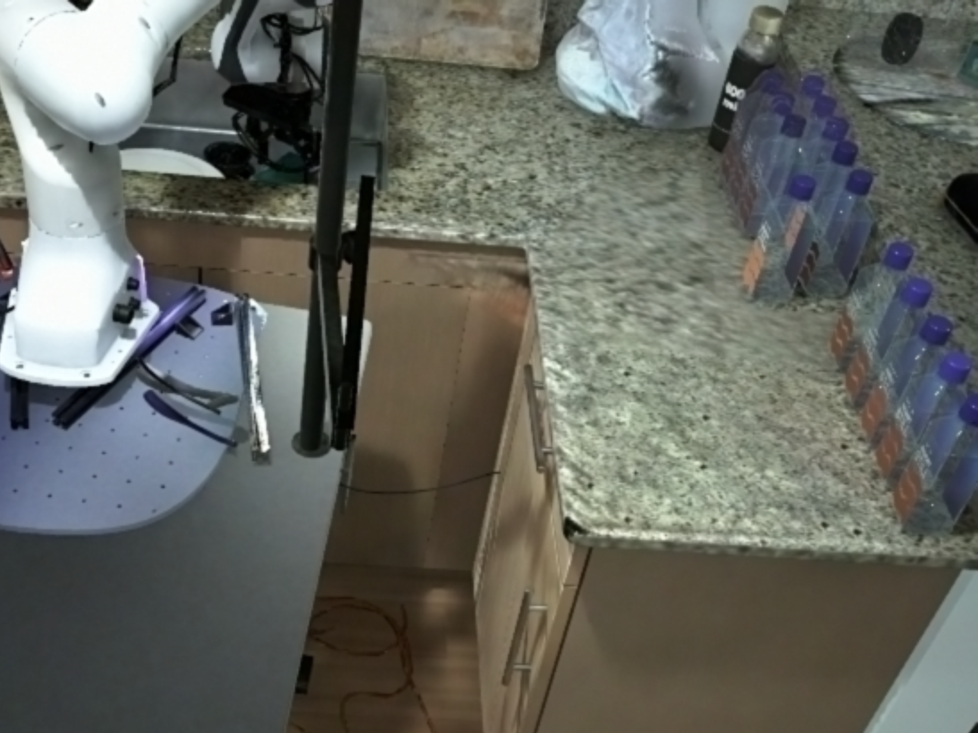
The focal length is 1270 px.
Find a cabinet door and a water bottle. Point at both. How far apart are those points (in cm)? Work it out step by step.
Cabinet door: at (521, 531), depth ~ 187.6 cm
Water bottle: at (767, 254), depth ~ 172.0 cm
Difference across the image ~ 50.2 cm
Depth difference = 187.6 - 172.0 = 15.6 cm
Distance = sqrt(difference across the image**2 + depth difference**2) = sqrt(50.2**2 + 15.6**2) = 52.6 cm
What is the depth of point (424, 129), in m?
2.04
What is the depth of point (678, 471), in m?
1.51
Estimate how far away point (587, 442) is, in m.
1.53
